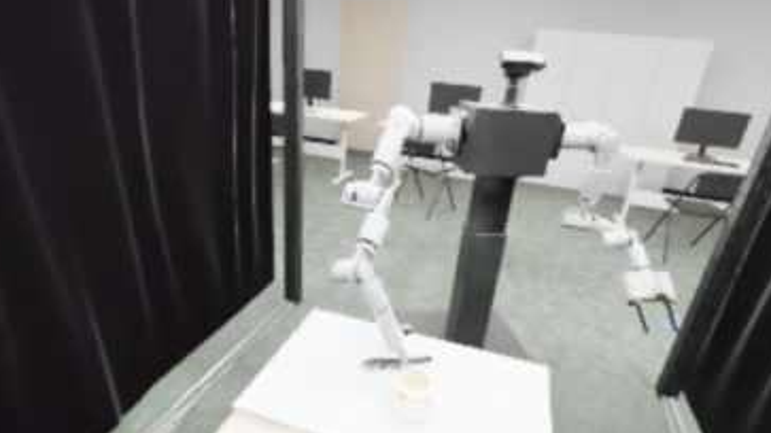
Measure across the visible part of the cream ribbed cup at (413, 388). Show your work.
Physical span: about 13.4 cm
Edges: (407, 421), (418, 369)
Apparent span = sqrt((418 - 407)^2 + (421 - 369)^2) = 53 px
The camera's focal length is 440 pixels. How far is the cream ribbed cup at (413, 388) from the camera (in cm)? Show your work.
Depth = focal length * physical span / apparent span = 440 * 13.4 / 53 = 111.2 cm
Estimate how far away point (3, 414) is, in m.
1.285
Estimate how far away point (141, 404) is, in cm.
192.5
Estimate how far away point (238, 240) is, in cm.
237.7
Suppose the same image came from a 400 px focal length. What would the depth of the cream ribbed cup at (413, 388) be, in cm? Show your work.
Depth = focal length * physical span / apparent span = 400 * 13.4 / 53 = 101.1 cm
